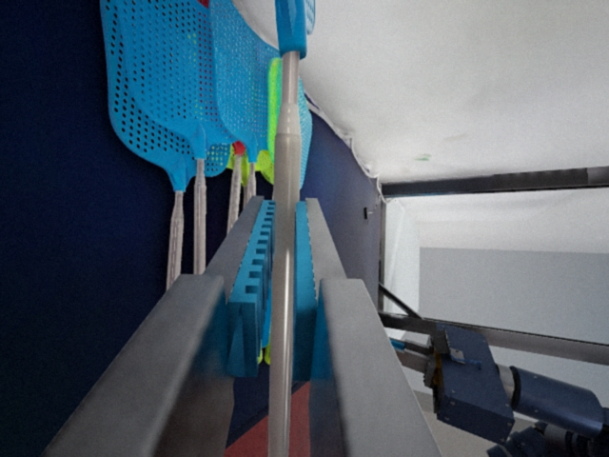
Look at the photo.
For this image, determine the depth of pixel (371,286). About 70.2 cm.
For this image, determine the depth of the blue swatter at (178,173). About 18.6 cm.
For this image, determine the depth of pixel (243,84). About 22.3 cm.
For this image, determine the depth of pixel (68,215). About 14.0 cm.
